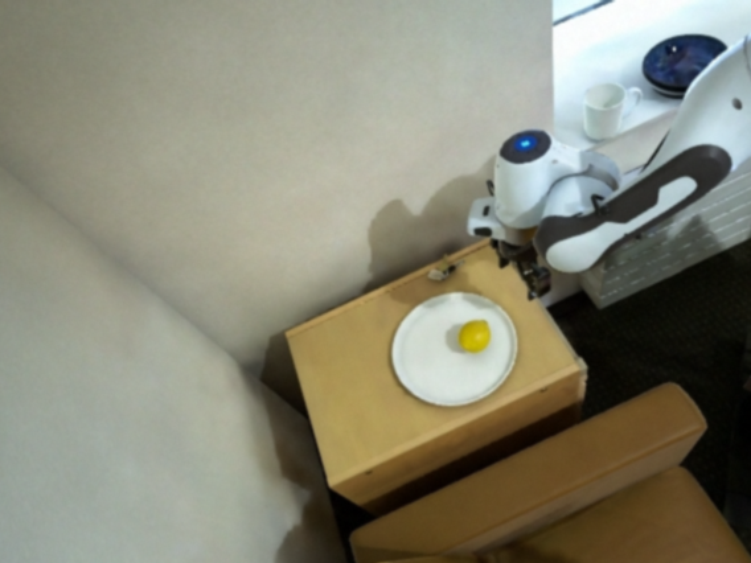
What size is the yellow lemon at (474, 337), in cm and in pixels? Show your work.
True size: about 6.7 cm
Edges: (474, 319), (474, 352)
Size in pixels = 352 - 319 = 33 px
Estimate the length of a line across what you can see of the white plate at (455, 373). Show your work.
True size: about 26.2 cm
Edges: (392, 348), (516, 348)
Size in pixels = 516 - 392 = 124 px
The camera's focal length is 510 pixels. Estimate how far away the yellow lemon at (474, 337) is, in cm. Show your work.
Depth = focal length * true size / size in pixels = 510 * 6.7 / 33 = 103.5 cm
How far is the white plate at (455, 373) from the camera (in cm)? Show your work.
Depth = focal length * true size / size in pixels = 510 * 26.2 / 124 = 107.8 cm
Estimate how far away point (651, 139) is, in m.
1.307
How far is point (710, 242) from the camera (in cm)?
158.9
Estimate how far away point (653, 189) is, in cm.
57.2
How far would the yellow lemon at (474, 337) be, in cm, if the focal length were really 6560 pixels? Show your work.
Depth = focal length * true size / size in pixels = 6560 * 6.7 / 33 = 1331.9 cm
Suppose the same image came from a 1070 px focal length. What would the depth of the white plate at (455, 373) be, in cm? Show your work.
Depth = focal length * true size / size in pixels = 1070 * 26.2 / 124 = 226.1 cm
